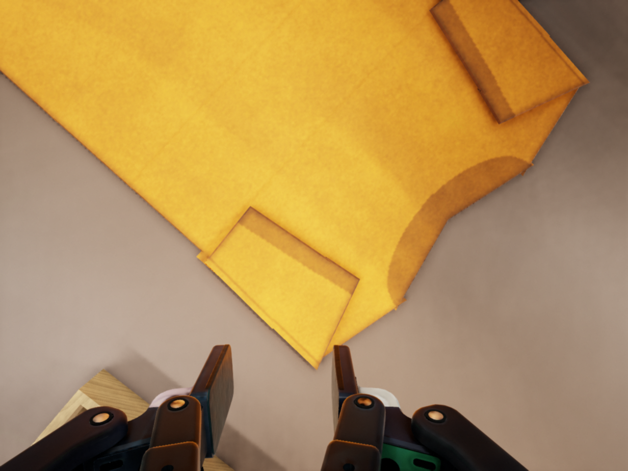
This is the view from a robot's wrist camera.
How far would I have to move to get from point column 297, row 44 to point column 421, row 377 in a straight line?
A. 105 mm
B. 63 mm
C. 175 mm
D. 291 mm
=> D. 291 mm
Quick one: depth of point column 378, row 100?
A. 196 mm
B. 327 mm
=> B. 327 mm
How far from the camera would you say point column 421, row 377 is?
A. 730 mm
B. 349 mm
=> B. 349 mm
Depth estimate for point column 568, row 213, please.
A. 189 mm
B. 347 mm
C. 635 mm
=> B. 347 mm
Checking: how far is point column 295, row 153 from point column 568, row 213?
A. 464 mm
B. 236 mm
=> B. 236 mm
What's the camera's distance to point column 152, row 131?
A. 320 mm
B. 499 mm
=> A. 320 mm
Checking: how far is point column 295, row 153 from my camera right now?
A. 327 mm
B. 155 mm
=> A. 327 mm
